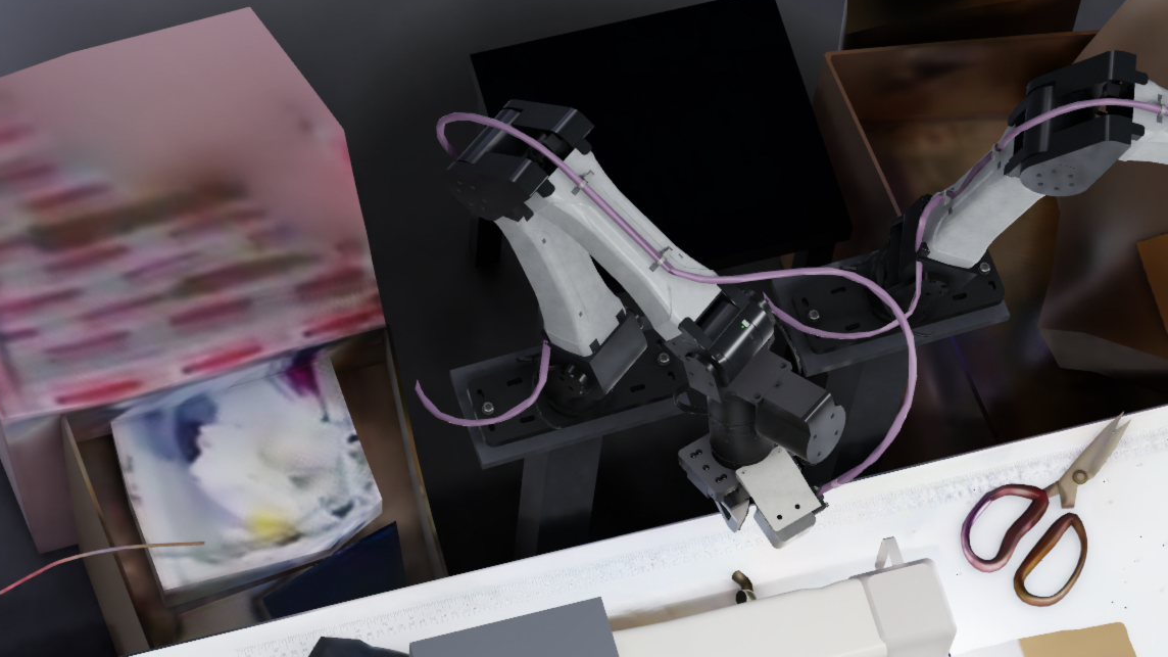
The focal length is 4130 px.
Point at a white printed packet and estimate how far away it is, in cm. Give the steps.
Pixel: (257, 440)
Endpoints: (133, 516), (361, 445)
Span in pixels = √((361 - 133)² + (516 - 445)²) = 239 px
Actual span ≈ 25.0 cm
Distance from the camera = focal length · actual span / span in pixels = 4130 · 25.0 / 239 = 432.0 cm
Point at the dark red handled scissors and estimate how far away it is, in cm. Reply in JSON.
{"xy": [1102, 448], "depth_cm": 394.1}
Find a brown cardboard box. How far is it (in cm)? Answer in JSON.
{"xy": [337, 360], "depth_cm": 439.8}
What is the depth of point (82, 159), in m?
4.420
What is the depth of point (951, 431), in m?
4.347
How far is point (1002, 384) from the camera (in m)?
4.423
